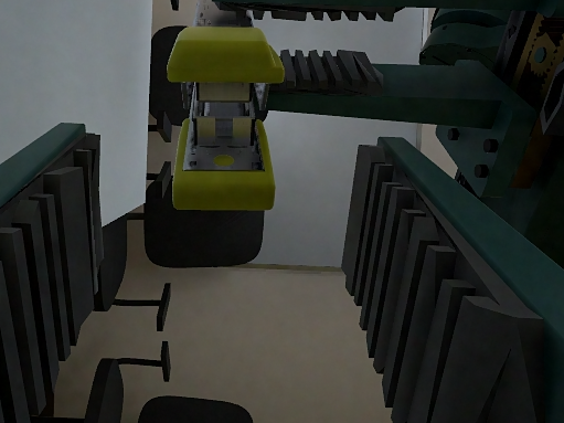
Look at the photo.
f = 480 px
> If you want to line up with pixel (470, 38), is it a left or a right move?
My answer: right.
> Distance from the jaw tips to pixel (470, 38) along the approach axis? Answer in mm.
Looks like 279 mm.
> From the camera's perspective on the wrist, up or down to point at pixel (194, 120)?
Shift up.
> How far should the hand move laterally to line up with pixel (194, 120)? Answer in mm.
That's 6 mm to the left.
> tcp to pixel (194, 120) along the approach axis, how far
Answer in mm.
10 mm in the pointing direction.
